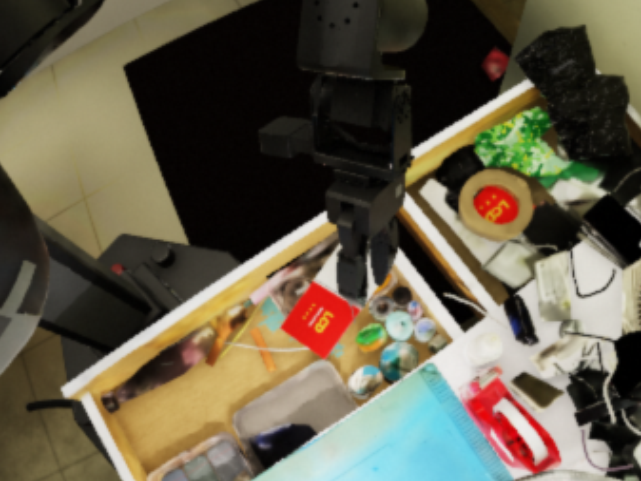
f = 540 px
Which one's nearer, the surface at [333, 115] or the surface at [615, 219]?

The surface at [333, 115]

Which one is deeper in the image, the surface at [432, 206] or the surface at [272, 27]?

The surface at [272, 27]

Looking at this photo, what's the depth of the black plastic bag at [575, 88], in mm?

Roughly 825 millimetres

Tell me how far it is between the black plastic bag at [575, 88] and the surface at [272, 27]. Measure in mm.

Roughly 1358 millimetres

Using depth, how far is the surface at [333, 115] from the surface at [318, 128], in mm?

Roughly 45 millimetres

